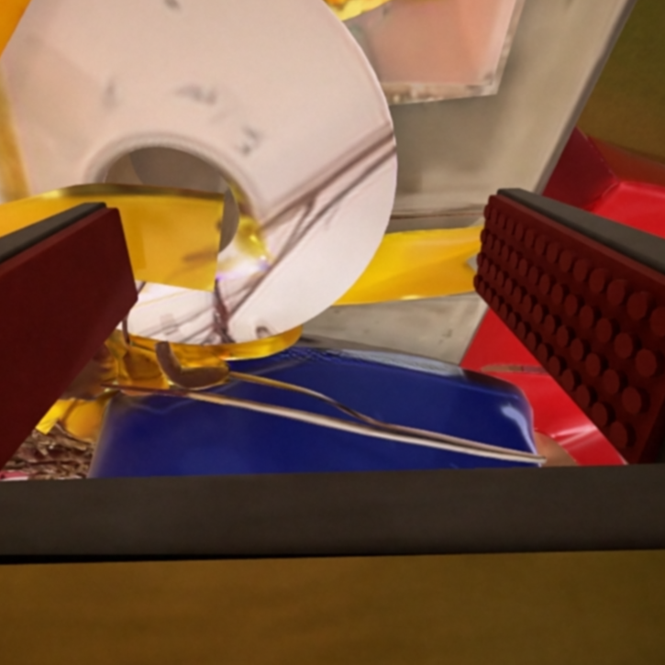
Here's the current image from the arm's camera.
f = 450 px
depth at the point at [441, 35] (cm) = 11
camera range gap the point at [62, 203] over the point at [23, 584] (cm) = 8
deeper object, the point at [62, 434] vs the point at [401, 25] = point at [62, 434]
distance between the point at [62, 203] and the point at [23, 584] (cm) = 11
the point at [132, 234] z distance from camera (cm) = 11
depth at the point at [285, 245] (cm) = 12
